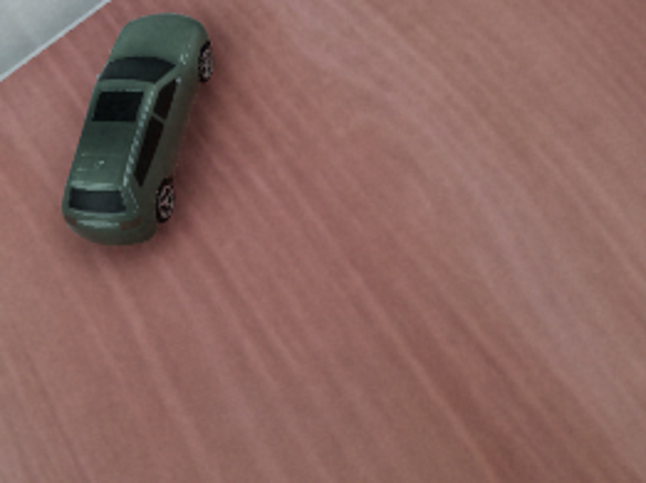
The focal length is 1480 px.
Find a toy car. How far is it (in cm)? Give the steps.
Position in the image: (174, 58)
Opposite edges: (105, 244), (171, 12)
Apparent size = √((171 - 105)² + (244 - 12)²) = 241 px
Real size ≈ 6.8 cm
Depth = focal length · real size / apparent size = 1480 · 6.8 / 241 = 41.8 cm
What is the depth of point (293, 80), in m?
0.393
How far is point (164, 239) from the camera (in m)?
0.385
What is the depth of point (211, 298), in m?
0.370
